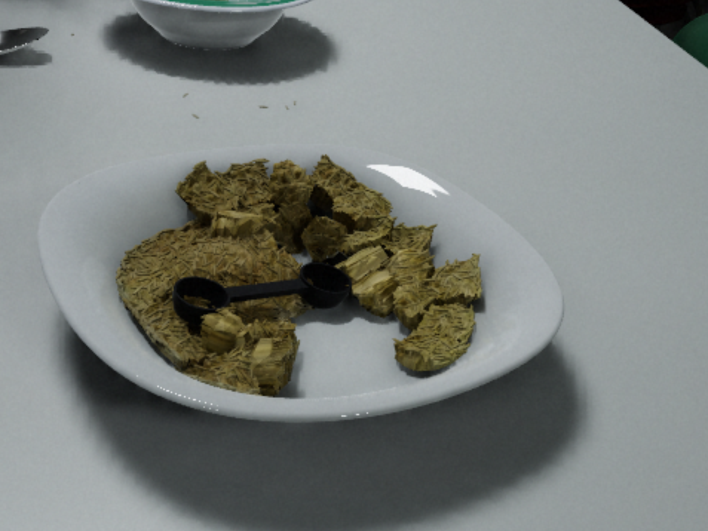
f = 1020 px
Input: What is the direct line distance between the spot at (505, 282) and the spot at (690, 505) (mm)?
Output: About 125 mm.
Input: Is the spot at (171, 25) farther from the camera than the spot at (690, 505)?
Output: Yes.
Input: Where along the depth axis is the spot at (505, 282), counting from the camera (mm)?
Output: About 453 mm.
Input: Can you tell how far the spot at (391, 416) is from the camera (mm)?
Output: About 413 mm.
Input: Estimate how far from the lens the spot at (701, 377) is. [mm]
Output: About 457 mm.
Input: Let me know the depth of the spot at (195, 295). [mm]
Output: About 435 mm.
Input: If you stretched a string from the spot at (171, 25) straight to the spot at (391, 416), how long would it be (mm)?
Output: About 409 mm.
